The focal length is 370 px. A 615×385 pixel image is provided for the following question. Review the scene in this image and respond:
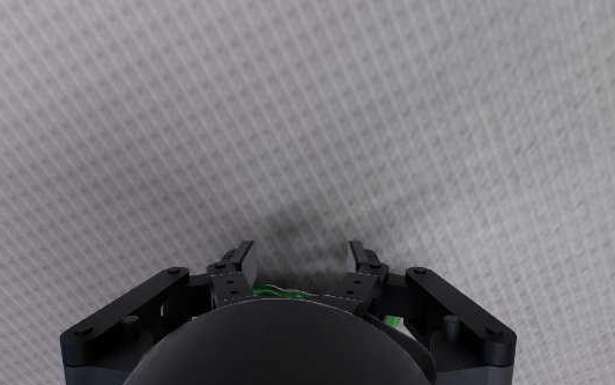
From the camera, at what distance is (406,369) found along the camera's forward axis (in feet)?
0.228

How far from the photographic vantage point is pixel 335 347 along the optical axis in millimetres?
63

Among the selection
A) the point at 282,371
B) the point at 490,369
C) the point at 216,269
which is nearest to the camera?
the point at 282,371

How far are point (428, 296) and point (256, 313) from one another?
0.087 metres

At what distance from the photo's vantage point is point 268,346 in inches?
2.38

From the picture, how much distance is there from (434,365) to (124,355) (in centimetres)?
9.1

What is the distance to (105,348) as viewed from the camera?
11.4 centimetres

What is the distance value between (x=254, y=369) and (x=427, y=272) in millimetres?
117

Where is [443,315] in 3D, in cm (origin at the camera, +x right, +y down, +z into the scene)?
(4.7, 4.3, 12.7)

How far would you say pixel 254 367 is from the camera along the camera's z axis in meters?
0.055

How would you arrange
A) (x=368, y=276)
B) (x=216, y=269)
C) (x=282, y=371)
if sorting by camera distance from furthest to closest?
(x=216, y=269) > (x=368, y=276) > (x=282, y=371)

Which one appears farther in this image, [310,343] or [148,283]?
[148,283]

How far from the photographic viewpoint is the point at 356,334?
70 millimetres

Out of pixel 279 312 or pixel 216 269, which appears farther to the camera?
pixel 216 269

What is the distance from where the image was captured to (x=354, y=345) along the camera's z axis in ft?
0.217

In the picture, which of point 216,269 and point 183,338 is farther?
point 216,269

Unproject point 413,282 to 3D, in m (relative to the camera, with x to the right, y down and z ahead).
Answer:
(0.043, 0.037, 0.149)

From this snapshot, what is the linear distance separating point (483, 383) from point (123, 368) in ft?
0.343

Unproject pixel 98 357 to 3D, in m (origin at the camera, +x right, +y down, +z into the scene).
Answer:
(-0.062, 0.049, 0.111)

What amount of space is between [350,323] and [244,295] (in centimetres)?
6.0

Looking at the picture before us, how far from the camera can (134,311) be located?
0.413 feet

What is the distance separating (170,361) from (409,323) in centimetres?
11.5

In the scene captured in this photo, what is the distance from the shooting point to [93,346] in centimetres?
11.0
